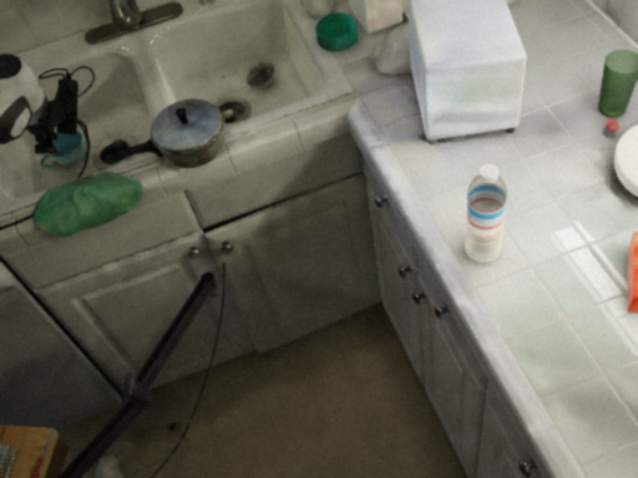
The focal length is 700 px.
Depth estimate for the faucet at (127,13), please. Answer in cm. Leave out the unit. 155
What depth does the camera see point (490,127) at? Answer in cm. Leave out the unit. 140
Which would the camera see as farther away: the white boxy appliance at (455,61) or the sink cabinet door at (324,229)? sink cabinet door
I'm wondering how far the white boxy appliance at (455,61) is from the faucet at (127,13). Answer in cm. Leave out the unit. 75
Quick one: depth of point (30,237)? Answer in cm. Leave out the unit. 149
